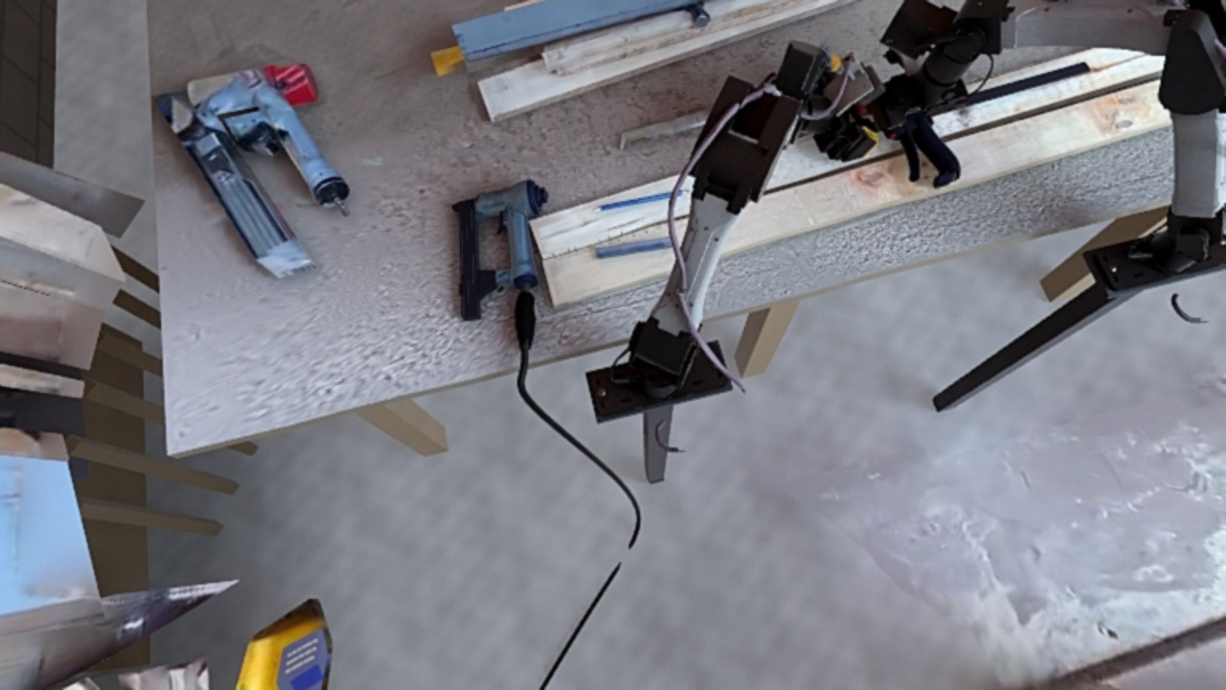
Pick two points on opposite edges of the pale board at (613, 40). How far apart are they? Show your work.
Physical size: about 26.4 cm
Opposite edges: (544, 60), (689, 20)
Apparent size = sqrt((689 - 544)^2 + (60 - 20)^2) = 150 px
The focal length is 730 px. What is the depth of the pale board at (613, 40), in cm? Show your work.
Depth = focal length * physical size / apparent size = 730 * 26.4 / 150 = 128.5 cm
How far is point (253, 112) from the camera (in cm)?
127.7
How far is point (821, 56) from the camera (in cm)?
105.7
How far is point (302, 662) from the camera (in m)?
1.641
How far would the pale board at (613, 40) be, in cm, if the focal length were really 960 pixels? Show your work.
Depth = focal length * physical size / apparent size = 960 * 26.4 / 150 = 169.0 cm
